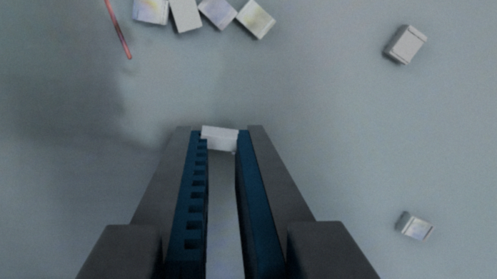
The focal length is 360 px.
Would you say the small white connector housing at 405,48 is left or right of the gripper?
right
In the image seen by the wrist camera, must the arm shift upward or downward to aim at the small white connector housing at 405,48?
up
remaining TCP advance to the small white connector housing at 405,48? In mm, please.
14 millimeters
